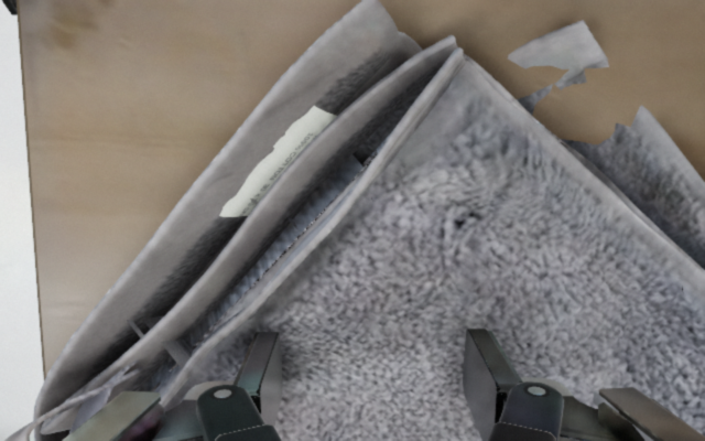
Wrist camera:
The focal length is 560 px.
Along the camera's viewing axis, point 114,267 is 18.2 centimetres out.
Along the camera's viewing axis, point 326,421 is 17.9 centimetres out.
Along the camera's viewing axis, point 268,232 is 16.7 centimetres out.
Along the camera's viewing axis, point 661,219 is 17.3 centimetres out.
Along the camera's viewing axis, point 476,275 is 16.6 centimetres out.
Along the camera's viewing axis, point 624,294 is 16.8 centimetres out.
